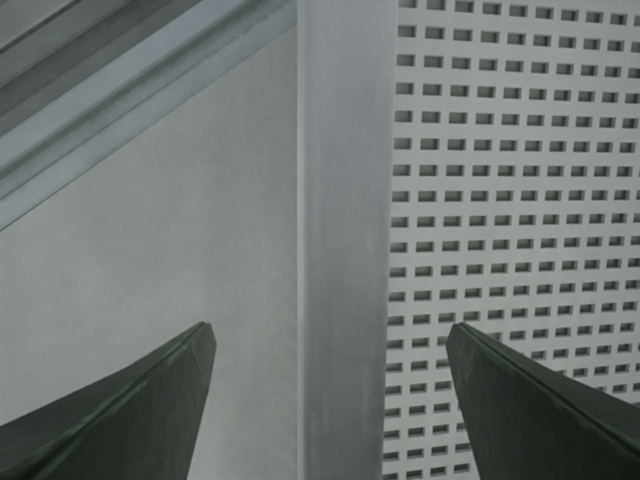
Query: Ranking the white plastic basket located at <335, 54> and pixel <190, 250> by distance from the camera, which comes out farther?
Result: pixel <190, 250>
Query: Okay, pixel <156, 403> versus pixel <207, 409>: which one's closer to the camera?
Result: pixel <156, 403>
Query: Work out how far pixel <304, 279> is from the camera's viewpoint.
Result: about 9 cm
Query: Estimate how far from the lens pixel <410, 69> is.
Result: about 19 cm
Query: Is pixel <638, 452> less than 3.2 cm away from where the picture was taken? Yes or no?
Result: no
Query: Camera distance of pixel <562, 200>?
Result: about 21 cm
